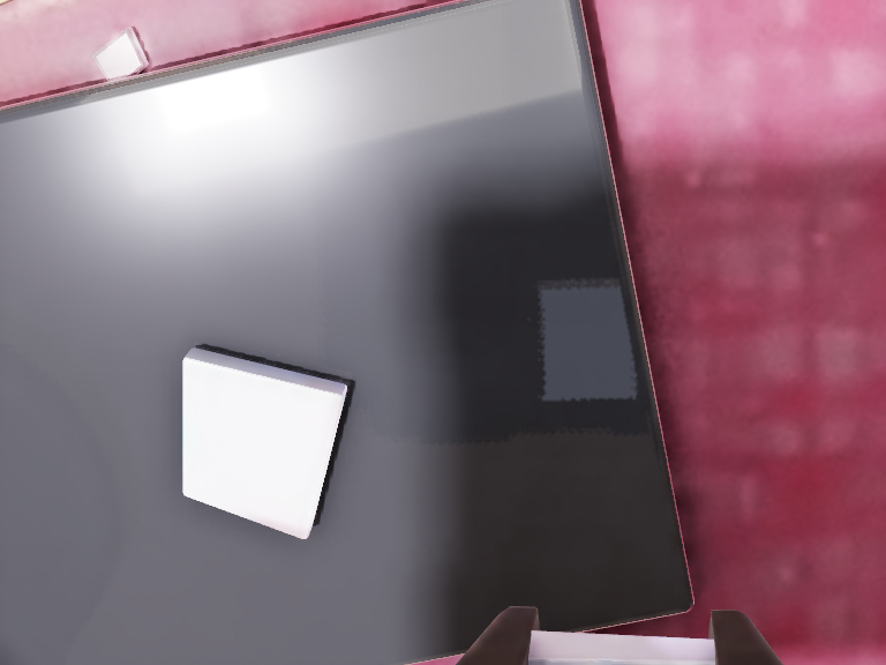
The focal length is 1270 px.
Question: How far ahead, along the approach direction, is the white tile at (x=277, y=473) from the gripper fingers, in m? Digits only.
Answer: 0.035

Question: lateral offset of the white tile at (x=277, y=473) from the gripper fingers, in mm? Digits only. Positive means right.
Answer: -42

